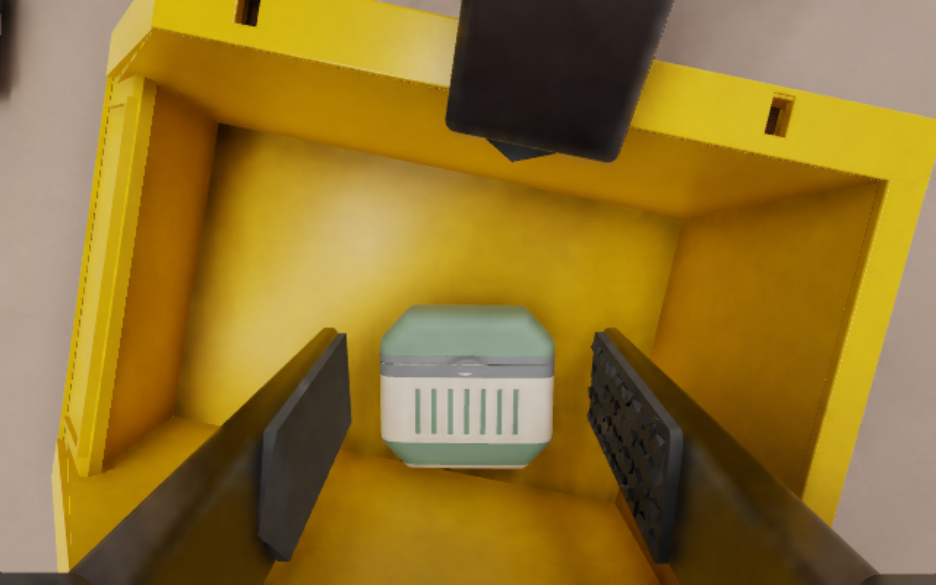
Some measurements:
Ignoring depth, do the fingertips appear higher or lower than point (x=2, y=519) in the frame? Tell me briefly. In the frame, the fingertips appear higher than point (x=2, y=519).
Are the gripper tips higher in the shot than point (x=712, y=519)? Yes.
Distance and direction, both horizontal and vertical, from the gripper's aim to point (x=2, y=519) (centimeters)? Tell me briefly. Correction is 14.8 cm left and 5.8 cm down.
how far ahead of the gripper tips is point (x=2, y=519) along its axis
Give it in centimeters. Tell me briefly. Roughly 2.0 cm.
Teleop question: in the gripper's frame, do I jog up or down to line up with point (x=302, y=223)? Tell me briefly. It's up.
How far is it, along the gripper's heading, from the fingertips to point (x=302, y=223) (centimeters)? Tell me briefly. I'd say 3.1 cm.
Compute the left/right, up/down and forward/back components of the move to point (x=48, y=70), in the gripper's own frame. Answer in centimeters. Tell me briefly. It's 12.5 cm left, 7.9 cm up and 4.4 cm forward.
